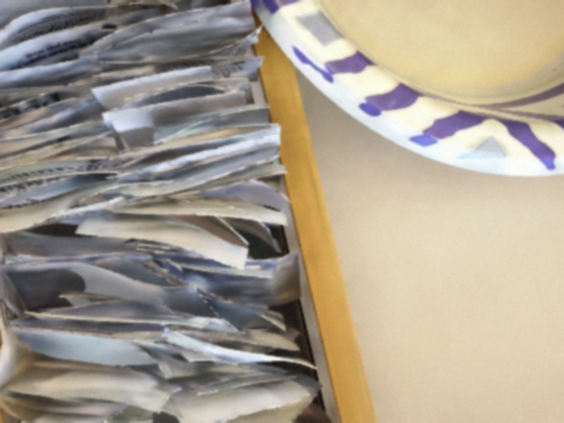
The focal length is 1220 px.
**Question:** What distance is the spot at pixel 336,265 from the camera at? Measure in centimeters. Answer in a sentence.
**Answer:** The distance from the camera to the spot at pixel 336,265 is 27.9 centimeters.

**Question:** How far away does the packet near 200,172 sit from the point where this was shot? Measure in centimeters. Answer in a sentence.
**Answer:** In camera coordinates, the packet near 200,172 has a depth of 27.1 centimeters.

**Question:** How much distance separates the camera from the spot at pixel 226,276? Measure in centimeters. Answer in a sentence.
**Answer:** The spot at pixel 226,276 is at a depth of 28.2 centimeters.

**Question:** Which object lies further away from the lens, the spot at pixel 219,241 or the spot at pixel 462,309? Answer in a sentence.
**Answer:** Seen from the camera, of the spot at pixel 219,241 and the spot at pixel 462,309 the further one is the spot at pixel 462,309.

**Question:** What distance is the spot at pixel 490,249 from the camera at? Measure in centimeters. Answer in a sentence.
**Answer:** Measured from the camera, the spot at pixel 490,249 is 34.2 centimeters away.

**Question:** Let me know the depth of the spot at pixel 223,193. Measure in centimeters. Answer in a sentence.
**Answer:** In this image, the depth of the spot at pixel 223,193 is roughly 29.1 centimeters.

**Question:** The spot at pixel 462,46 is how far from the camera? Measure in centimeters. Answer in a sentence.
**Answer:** The distance from the camera to the spot at pixel 462,46 is 32.9 centimeters.

